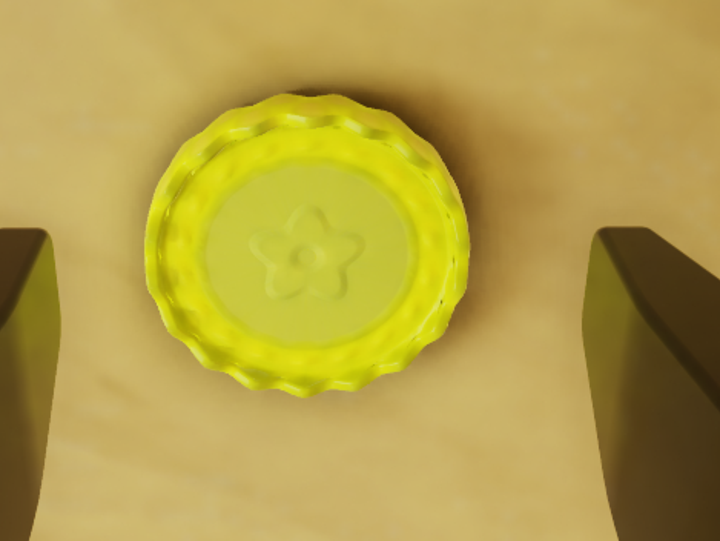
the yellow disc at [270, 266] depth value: 5.4 inches
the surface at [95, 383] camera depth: 5.9 inches
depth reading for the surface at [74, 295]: 5.7 inches
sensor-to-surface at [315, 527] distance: 6.3 inches
